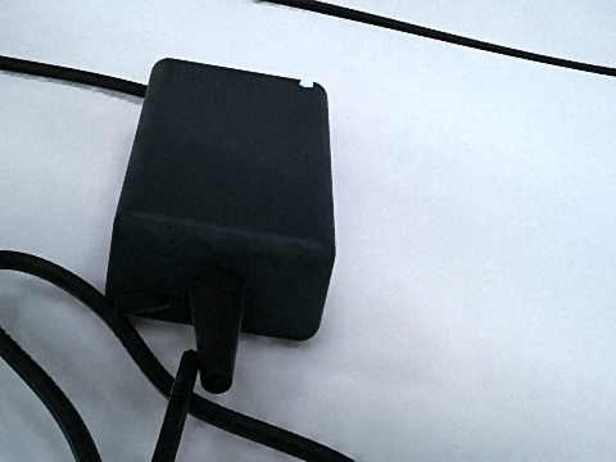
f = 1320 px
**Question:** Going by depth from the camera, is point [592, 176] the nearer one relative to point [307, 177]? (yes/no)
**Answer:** No

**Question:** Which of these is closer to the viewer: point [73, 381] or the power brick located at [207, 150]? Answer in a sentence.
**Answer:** The nearer to the camera, of point [73, 381] and the power brick located at [207, 150], is point [73, 381].

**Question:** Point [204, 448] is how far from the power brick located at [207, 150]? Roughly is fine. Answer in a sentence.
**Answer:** As the crow flies, the power brick located at [207, 150] to point [204, 448] is 3 in.

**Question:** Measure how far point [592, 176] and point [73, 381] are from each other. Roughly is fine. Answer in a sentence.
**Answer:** The actual distance between point [592, 176] and point [73, 381] is close to 8 in.

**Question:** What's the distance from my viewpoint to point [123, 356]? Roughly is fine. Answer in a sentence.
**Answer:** The camera is separated from point [123, 356] by 11 in.

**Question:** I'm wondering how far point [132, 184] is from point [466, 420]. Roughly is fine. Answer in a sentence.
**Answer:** Point [466, 420] and point [132, 184] are 4 in apart.

